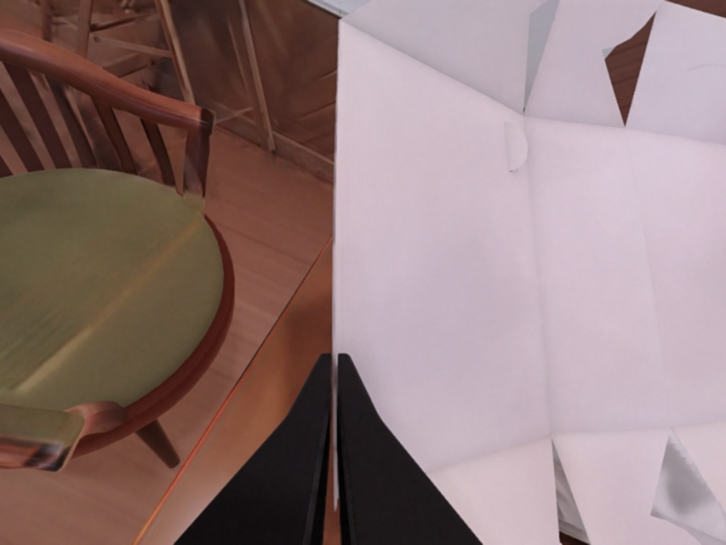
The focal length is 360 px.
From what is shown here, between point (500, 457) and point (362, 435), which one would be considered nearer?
point (362, 435)

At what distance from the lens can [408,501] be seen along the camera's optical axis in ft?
0.173

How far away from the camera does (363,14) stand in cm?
12.9

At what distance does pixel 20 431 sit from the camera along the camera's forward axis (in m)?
0.312

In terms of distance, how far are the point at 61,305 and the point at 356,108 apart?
623 millimetres

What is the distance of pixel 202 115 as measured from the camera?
63.4 cm

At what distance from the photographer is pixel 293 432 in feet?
0.220

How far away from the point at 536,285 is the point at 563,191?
0.054 meters

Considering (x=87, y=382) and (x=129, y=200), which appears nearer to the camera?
(x=87, y=382)

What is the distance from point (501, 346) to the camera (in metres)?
0.162

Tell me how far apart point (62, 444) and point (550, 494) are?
1.311ft

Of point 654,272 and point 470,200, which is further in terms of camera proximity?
point 654,272

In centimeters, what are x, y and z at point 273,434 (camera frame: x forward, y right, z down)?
(6.6, -1.7, 3.0)

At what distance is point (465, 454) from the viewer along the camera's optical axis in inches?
5.60

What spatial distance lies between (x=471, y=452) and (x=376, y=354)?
5.9cm

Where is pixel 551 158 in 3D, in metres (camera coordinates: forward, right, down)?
(0.198, 0.098, -0.059)

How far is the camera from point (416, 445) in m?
0.129
